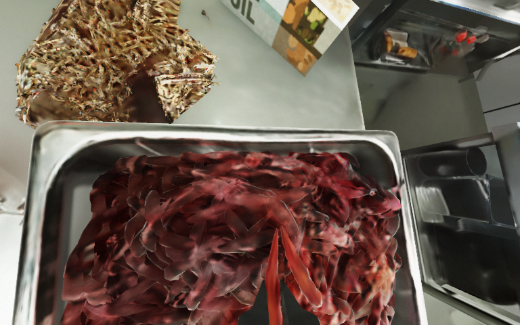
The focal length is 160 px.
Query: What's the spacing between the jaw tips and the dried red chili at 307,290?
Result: roughly 1 in
